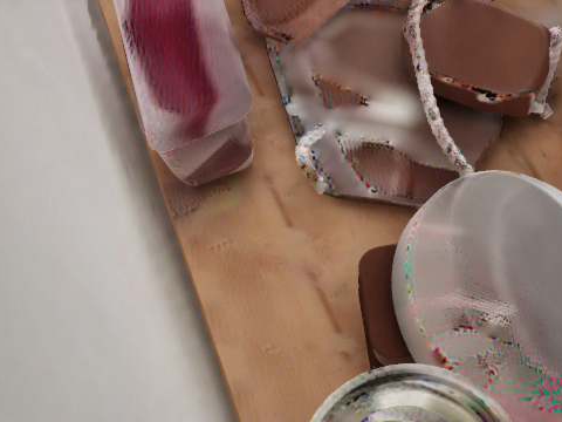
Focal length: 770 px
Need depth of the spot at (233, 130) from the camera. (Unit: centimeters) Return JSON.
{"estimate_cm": 37.1}
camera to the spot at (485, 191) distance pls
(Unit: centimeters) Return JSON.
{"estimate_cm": 31.5}
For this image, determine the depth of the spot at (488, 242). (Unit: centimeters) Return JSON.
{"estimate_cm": 30.4}
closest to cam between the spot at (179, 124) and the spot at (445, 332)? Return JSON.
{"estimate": "spot at (445, 332)"}
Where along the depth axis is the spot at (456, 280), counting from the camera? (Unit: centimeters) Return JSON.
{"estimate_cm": 29.1}
